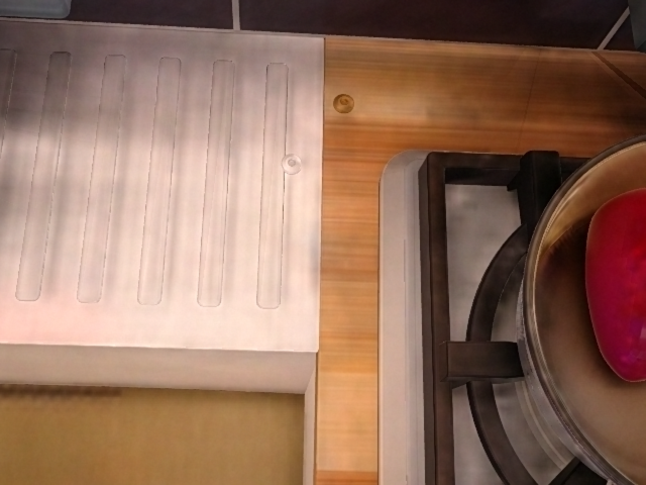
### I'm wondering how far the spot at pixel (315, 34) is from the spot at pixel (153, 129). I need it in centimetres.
Approx. 6.7 centimetres

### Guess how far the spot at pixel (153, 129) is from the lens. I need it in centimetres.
Approx. 25.9 centimetres

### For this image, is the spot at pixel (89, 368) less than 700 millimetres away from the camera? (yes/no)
Yes

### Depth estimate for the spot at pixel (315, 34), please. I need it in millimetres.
Approx. 275 millimetres

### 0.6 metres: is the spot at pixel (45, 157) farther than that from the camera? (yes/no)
No

